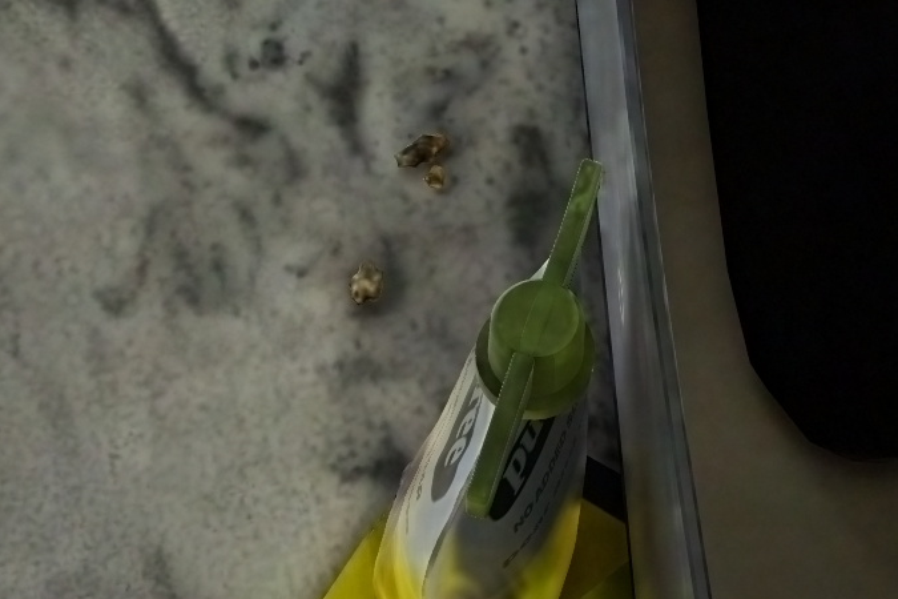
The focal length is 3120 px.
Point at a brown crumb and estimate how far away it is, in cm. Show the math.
Pixel: (410, 156)
Edge pixels: (400, 167), (444, 135)
Size in the image = sqrt((444 - 400)^2 + (167 - 135)^2) = 54 px
Actual size: about 1.1 cm
Depth = focal length * actual size / size in the image = 3120 * 1.1 / 54 = 63.6 cm
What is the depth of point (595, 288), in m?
0.636
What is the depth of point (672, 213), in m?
0.636
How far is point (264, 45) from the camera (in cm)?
65.0
